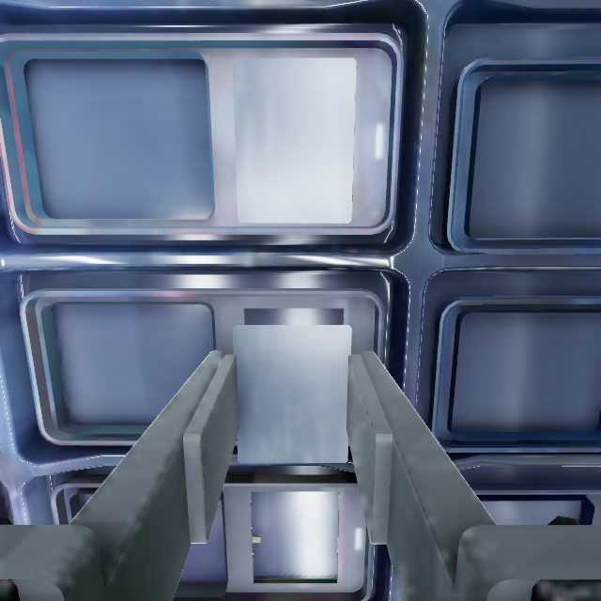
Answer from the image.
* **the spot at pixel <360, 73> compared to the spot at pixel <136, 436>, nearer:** the spot at pixel <360, 73>
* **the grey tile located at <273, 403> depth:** 11.1 centimeters
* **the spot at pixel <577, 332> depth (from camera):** 12.3 centimeters
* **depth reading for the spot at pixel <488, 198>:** 11.4 centimeters
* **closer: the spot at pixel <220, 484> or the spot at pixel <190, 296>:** the spot at pixel <220, 484>
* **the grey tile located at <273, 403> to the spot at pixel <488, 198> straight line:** 8.3 centimeters
